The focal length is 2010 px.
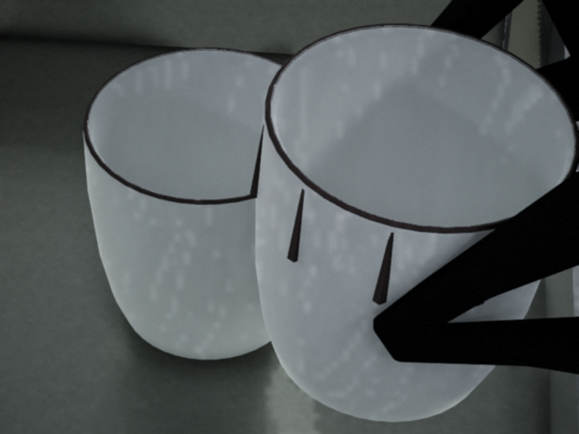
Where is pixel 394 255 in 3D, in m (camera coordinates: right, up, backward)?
(0.025, -0.009, -0.474)

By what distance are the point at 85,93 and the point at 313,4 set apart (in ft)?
0.313

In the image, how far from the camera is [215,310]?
64.7cm

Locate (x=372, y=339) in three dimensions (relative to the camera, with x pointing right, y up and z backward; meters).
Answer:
(0.020, -0.030, -0.496)

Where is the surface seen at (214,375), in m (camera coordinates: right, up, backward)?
(-0.025, -0.053, -0.672)

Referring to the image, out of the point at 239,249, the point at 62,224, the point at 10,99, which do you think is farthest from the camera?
the point at 10,99

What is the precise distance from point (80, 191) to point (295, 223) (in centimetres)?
26.8

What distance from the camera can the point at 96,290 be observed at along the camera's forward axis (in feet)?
2.301

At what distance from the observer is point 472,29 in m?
0.529

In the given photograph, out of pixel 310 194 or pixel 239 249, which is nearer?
pixel 310 194

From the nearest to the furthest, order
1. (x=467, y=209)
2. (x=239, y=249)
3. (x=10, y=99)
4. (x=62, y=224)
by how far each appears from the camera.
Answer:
(x=467, y=209) < (x=239, y=249) < (x=62, y=224) < (x=10, y=99)

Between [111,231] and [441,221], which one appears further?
[111,231]

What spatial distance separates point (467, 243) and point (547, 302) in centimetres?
22.8

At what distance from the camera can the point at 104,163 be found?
2.053 feet

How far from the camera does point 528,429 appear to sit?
2.154ft

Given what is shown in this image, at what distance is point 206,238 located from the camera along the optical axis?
24.53 inches

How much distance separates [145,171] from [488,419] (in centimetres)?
14.4

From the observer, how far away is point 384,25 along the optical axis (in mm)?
523

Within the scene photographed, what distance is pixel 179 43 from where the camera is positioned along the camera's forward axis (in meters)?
0.805

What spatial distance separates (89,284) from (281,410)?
3.51 inches

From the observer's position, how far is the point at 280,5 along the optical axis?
2.589 feet

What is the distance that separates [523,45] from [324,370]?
29.2 centimetres

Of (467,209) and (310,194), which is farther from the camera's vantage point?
(467,209)
